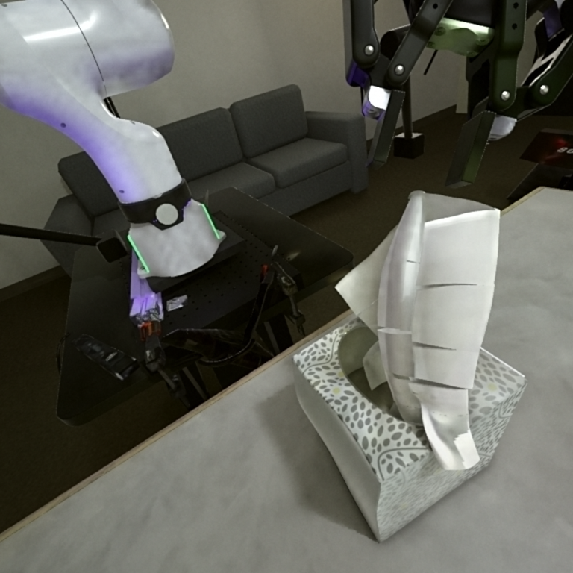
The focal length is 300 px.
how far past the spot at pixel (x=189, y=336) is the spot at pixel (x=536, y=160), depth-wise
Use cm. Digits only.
104.6
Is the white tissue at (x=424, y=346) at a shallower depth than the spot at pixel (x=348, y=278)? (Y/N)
Y
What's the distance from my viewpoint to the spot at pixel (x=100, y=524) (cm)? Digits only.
29.5
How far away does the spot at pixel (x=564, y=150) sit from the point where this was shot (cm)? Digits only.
137.9
